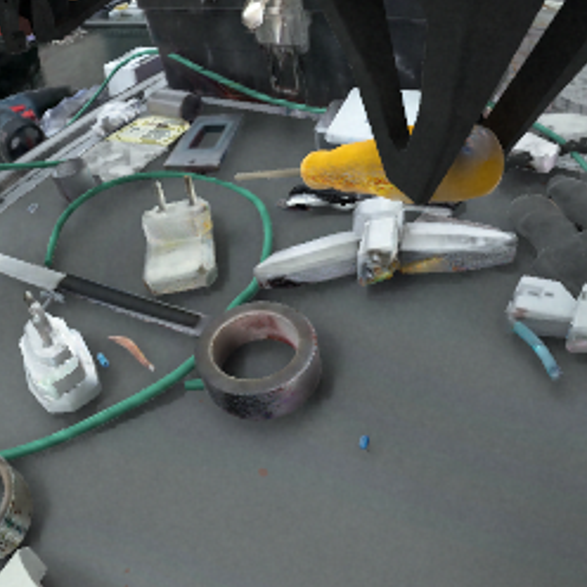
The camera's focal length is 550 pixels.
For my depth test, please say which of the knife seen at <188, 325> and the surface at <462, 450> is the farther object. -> The knife seen at <188, 325>.
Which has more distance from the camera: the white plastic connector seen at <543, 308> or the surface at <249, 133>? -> The surface at <249, 133>.
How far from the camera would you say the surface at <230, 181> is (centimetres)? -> 39.8 centimetres.
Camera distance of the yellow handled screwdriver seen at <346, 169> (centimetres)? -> 16.9 centimetres.
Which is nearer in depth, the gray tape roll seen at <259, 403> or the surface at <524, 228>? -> The gray tape roll seen at <259, 403>.
